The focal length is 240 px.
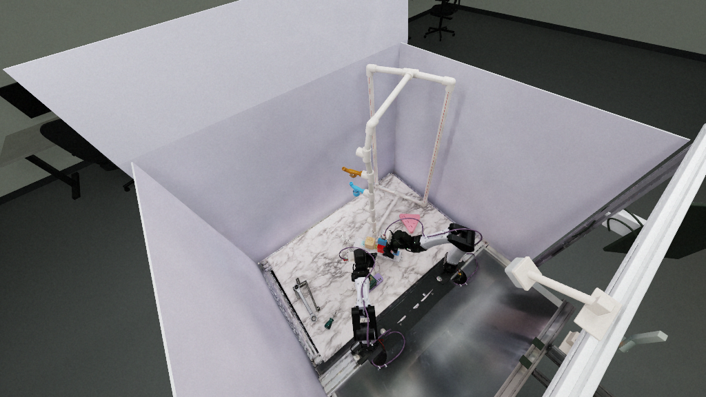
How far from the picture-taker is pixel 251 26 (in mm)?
785

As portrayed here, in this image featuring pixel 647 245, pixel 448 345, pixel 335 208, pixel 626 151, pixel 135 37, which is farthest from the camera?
pixel 335 208

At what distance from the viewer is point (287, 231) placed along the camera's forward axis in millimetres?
1530

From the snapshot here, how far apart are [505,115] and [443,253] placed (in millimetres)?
838

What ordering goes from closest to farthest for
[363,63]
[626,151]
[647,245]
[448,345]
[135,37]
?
[647,245], [135,37], [626,151], [363,63], [448,345]

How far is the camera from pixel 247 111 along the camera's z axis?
0.924m

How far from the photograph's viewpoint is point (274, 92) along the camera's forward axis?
3.088ft

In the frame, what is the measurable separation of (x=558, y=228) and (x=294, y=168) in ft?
4.161

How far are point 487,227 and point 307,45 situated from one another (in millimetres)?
1328

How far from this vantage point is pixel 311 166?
1313mm

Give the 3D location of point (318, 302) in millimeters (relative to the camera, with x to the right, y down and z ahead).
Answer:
(-195, 593, 1354)

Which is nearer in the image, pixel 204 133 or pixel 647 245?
pixel 647 245

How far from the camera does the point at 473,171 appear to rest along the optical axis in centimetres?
124.8

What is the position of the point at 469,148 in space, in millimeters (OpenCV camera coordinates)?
(583, -251, 1190)

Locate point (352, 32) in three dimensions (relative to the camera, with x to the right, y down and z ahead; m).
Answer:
(-0.001, -0.691, 0.988)

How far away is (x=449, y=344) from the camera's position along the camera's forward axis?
1.175 metres

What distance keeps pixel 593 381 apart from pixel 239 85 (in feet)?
3.670

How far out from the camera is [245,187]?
1137 millimetres

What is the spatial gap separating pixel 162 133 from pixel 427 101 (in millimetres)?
1152

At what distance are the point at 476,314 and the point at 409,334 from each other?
14.63 inches

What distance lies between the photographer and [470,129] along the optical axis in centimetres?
112.0

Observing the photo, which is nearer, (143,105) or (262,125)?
(143,105)

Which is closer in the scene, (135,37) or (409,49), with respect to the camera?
(135,37)
